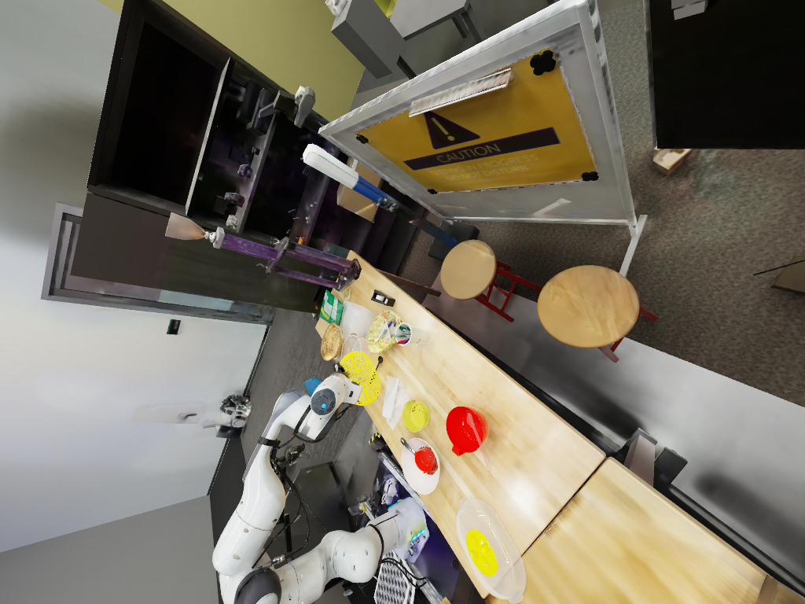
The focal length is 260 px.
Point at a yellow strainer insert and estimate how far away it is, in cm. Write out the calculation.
Pixel: (349, 356)
Edges: (352, 352), (372, 402)
Size in the image = √((372 − 352)² + (402 − 352)²) = 54 px
Physical size ≈ 22.8 cm
Distance = focal length × physical size / size in the image = 260 × 22.8 / 54 = 109.8 cm
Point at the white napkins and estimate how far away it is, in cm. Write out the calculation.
Pixel: (399, 399)
Edges: (392, 429), (399, 379)
Size in the image = √((399 − 392)² + (429 − 379)²) = 50 px
Physical size ≈ 22.2 cm
Distance = focal length × physical size / size in the image = 260 × 22.2 / 50 = 115.4 cm
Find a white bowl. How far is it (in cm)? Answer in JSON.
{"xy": [417, 484], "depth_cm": 94.3}
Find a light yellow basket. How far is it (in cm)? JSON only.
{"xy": [394, 340], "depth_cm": 118.1}
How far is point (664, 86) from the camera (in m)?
0.647
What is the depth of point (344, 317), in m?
1.574
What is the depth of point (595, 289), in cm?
98.5
